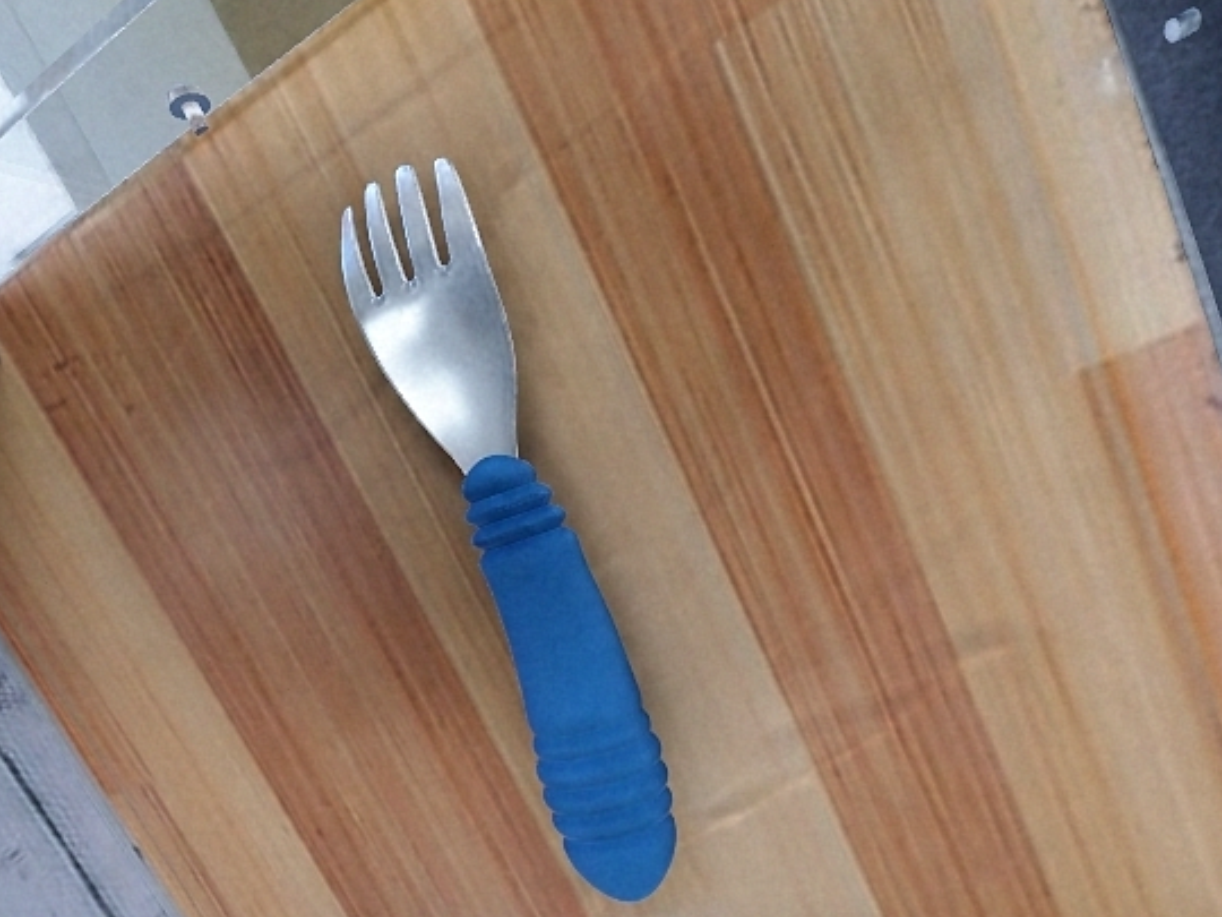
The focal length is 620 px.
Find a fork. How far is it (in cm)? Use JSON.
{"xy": [517, 524], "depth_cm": 10.8}
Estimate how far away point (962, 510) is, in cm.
10.3
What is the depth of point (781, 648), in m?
0.115
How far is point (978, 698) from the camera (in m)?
0.110
